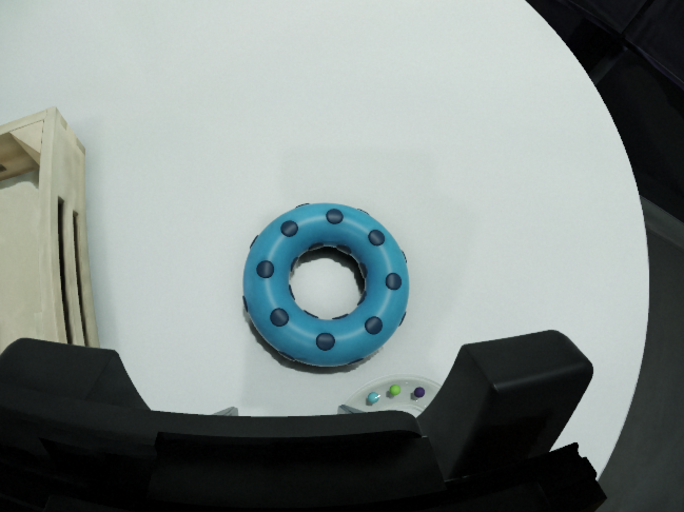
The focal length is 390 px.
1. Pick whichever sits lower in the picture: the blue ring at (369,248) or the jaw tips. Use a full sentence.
The jaw tips are lower in the picture.
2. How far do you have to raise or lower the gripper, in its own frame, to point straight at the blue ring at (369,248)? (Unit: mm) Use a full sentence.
The up/down move of the end effector in its own frame that lines it up with the blue ring at (369,248) is 34 mm up.
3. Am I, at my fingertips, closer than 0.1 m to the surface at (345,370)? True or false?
true
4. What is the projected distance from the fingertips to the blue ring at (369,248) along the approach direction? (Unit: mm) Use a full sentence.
In the pointing direction, the distance still to close between the jaws and the blue ring at (369,248) is 89 mm.
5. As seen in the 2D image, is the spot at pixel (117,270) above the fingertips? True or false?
True.
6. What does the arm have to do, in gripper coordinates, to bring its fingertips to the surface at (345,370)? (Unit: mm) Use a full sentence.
In the end effector's own frame, reaching the surface at (345,370) takes a move of 34 mm right, 33 mm down and 61 mm forward.
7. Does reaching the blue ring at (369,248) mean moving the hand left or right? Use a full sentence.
The blue ring at (369,248) is positioned to the gripper's right.
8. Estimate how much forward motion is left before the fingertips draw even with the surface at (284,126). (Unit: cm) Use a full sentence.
Depth-wise, along the approach, the surface at (284,126) lies in front of the fingers by 17.5 cm.
